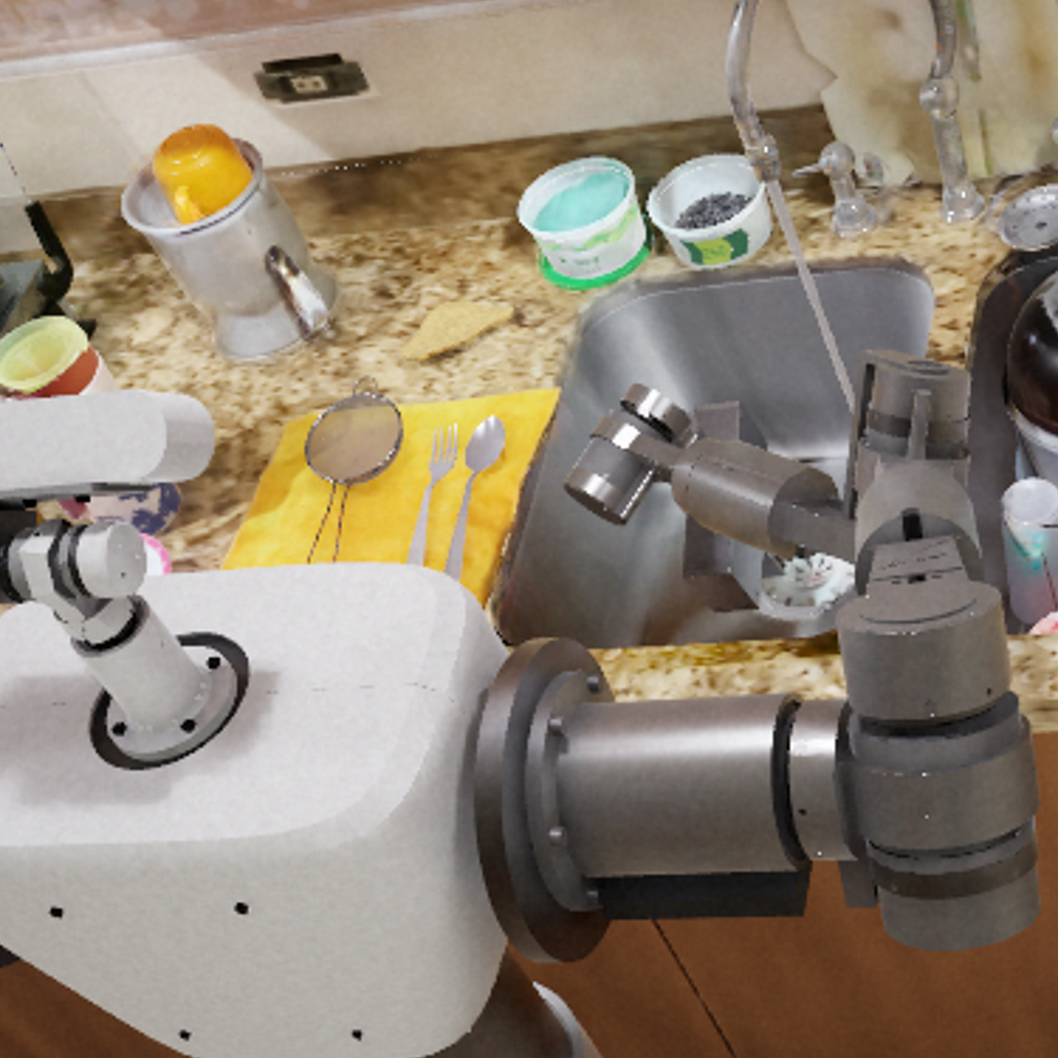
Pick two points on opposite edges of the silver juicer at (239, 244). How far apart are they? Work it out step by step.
True size ~ 12.7 cm
Edge pixels: (178, 282), (293, 212)
Apparent size = sqrt((293 - 178)**2 + (282 - 212)**2) = 135 px
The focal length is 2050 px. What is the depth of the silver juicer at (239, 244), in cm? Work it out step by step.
Distance = focal length * true size / apparent size = 2050 * 12.7 / 135 = 192.9 cm
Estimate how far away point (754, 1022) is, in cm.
198.3
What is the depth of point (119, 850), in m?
1.035
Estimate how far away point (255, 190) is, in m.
1.908
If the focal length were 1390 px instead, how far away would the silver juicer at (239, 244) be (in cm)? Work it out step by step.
Distance = focal length * true size / apparent size = 1390 * 12.7 / 135 = 130.8 cm
